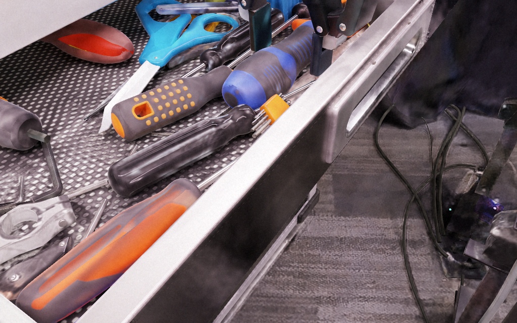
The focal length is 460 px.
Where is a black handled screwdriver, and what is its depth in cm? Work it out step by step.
Location: (146, 159)
Edges: (177, 131), (193, 162)
Size in the image = sqrt((193 - 177)^2 + (162 - 131)^2) = 35 px
Physical size ≈ 2.4 cm
Distance from the camera = focal length * physical size / size in the image = 460 * 2.4 / 35 = 31.5 cm
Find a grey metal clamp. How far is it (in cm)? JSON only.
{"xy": [63, 216], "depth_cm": 27.5}
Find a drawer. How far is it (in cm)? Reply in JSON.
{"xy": [214, 241], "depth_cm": 22.1}
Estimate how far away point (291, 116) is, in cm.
27.2
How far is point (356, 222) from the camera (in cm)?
124.5
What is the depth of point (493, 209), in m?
1.23
